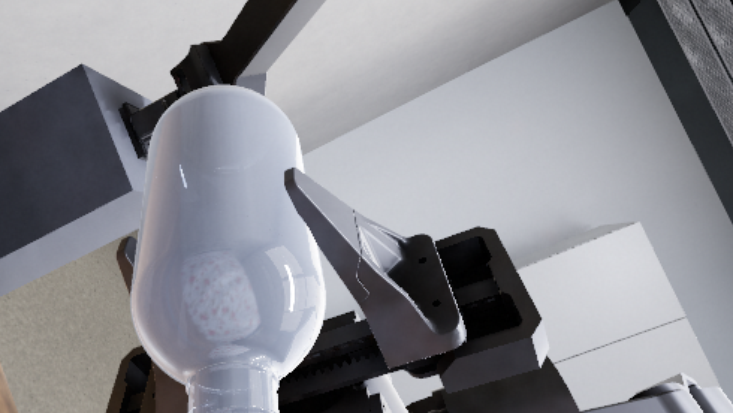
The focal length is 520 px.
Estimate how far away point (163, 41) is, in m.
1.325
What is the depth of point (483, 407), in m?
0.251
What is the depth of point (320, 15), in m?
1.529
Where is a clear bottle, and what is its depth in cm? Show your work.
Position in the image: (222, 228)
Edges: (130, 293), (319, 259)
Size in pixels = √((319 - 130)² + (293 - 259)²) = 192 px
Physical size ≈ 5.8 cm
Distance = focal length × physical size / size in pixels = 520 × 5.8 / 192 = 15.7 cm
